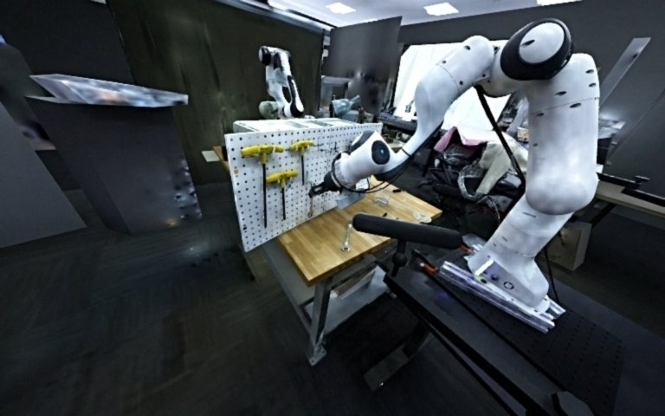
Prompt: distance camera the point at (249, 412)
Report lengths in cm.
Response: 88.2

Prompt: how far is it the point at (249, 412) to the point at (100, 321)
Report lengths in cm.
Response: 101.1

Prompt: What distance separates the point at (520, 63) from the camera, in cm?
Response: 40.6

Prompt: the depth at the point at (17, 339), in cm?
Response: 100.5

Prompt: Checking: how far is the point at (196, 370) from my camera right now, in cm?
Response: 98.2

